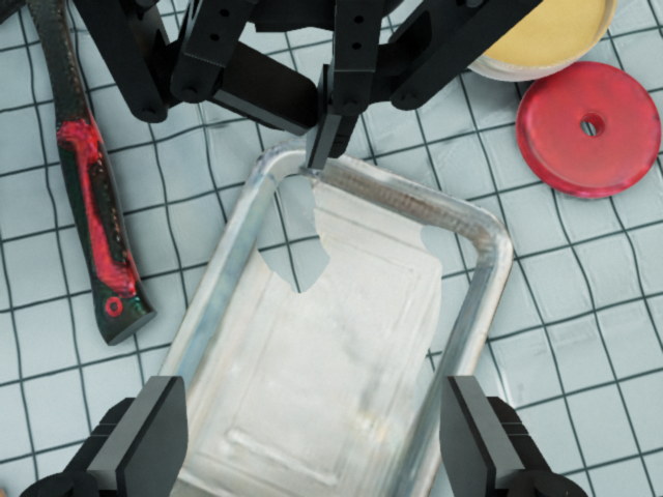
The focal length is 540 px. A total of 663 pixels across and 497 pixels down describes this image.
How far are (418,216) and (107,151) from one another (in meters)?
0.222

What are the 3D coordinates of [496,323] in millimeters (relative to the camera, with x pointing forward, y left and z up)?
(354, -107, -49)

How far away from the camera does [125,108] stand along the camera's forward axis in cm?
38.6

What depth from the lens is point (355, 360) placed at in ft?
1.161

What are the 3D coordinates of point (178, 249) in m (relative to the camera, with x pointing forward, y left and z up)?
(0.370, 0.104, 0.000)

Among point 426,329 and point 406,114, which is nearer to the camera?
point 426,329

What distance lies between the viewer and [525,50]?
1.118ft

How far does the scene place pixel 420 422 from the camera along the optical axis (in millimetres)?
344

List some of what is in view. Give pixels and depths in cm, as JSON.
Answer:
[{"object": "red round disc", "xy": [565, 90], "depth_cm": 37.2}]

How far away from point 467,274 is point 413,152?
0.093 metres

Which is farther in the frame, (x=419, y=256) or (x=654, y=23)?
(x=654, y=23)

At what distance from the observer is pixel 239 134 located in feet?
1.239

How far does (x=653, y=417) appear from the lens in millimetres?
349

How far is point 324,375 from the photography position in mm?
353

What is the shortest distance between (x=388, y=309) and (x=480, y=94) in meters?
0.166

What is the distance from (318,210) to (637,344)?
228mm

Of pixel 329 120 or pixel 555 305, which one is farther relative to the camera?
pixel 555 305

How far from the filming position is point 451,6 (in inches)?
6.13
